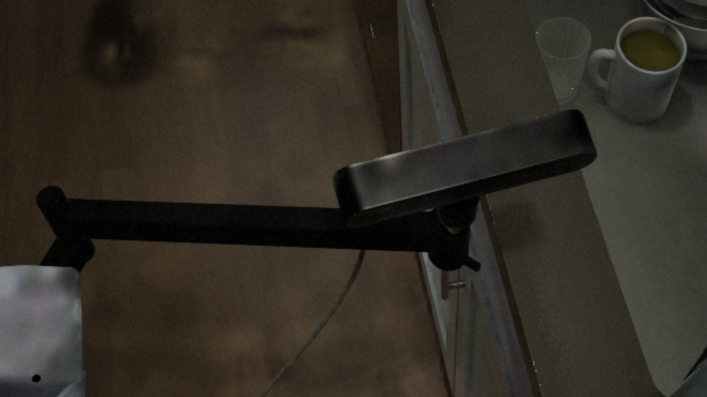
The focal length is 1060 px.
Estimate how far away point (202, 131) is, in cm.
222.1
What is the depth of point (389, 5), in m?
1.678
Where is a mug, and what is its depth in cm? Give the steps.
Location: (646, 54)
Endpoints: (606, 102), (682, 33)
Apparent span = sqrt((682 - 606)**2 + (102 - 33)**2) = 103 px
Real span ~ 12.8 cm
Distance from the camera = focal length * real span / apparent span = 1060 * 12.8 / 103 = 131.7 cm
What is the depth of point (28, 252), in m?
2.074
